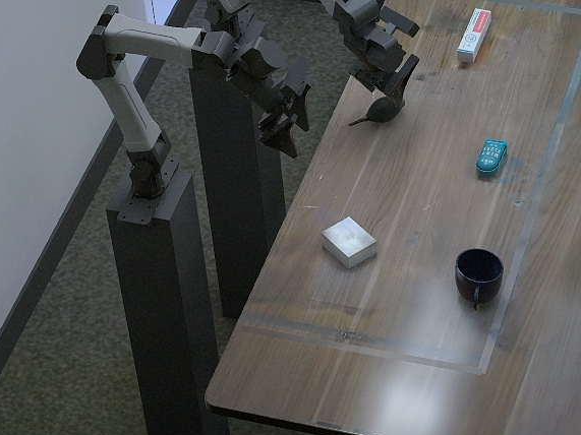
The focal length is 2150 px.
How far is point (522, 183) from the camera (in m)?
4.335
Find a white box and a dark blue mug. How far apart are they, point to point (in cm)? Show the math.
White box: at (354, 249), depth ≈ 420.8 cm
Dark blue mug: at (477, 272), depth ≈ 415.1 cm
Gap in the image plane ≈ 23.7 cm
Depth gap = 420.8 - 415.1 = 5.7 cm
Total distance = √(gap in the image plane² + depth gap²) = √(23.7² + 5.7²) = 24.4 cm
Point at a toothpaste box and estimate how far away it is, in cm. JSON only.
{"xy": [472, 46], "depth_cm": 460.5}
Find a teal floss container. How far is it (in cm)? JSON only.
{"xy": [495, 150], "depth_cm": 436.3}
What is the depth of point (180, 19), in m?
6.125
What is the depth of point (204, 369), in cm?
477.0
